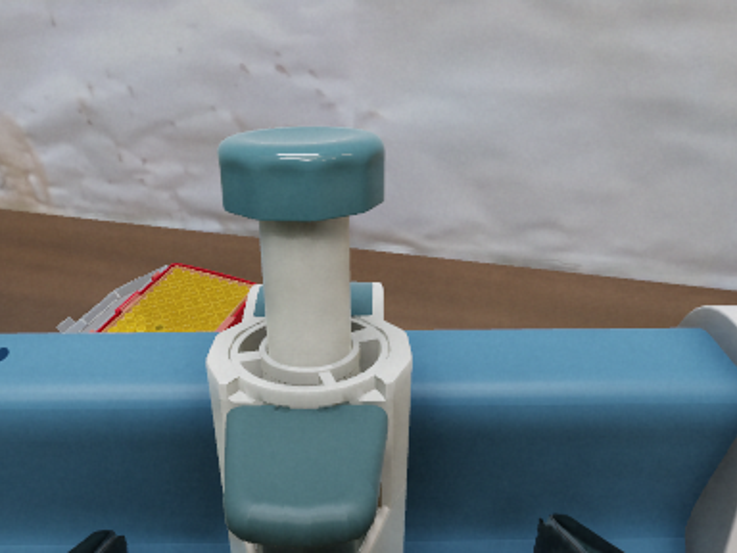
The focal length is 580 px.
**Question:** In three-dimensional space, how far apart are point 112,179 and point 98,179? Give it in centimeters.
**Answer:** That's roughly 1.7 centimeters.

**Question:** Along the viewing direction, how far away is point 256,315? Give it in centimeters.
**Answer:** Its depth is about 8.1 centimeters.

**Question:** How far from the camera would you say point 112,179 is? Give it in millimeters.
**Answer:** Depth: 634 millimeters.

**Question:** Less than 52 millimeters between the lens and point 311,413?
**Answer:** no

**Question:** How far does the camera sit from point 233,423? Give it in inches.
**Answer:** Point 233,423 sits about 2.5 inches away.

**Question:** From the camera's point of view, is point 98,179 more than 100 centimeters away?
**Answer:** no

